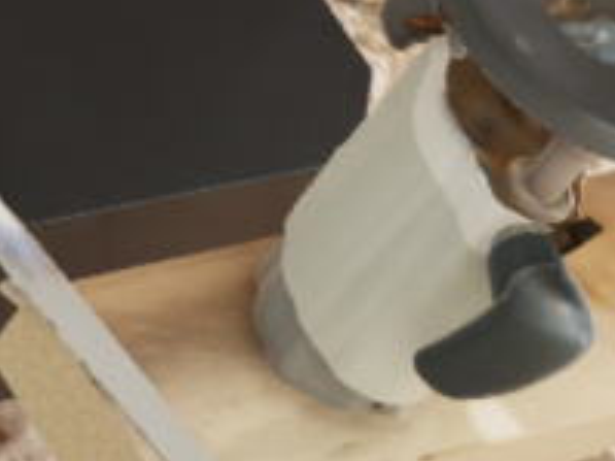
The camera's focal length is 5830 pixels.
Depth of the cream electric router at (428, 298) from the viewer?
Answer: 8.7 feet
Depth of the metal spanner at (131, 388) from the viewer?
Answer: 8.7 feet
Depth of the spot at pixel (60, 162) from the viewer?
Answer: 11.3 feet
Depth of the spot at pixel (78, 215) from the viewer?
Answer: 11.3 feet
